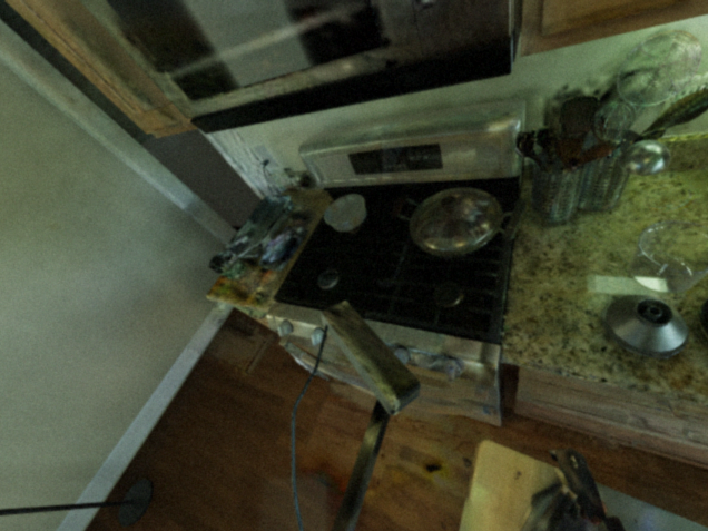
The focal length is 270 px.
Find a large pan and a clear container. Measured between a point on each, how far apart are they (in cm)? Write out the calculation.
Large pan: pixel (517, 219), depth: about 69.3 cm
Clear container: pixel (685, 256), depth: about 62.6 cm
Offset across the image: about 36.7 cm
Depth offset = 69.3 - 62.6 = 6.7 cm
Straight-line distance = sqrt(offset across the image^2 + depth offset^2) = sqrt(36.7^2 + 6.7^2) = 37.3 cm
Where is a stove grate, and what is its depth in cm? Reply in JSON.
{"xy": [315, 233], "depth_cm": 111.6}
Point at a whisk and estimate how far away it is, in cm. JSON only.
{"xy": [613, 101], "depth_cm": 59.9}
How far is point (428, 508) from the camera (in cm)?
122.9
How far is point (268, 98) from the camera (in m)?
0.565
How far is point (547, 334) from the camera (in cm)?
64.1
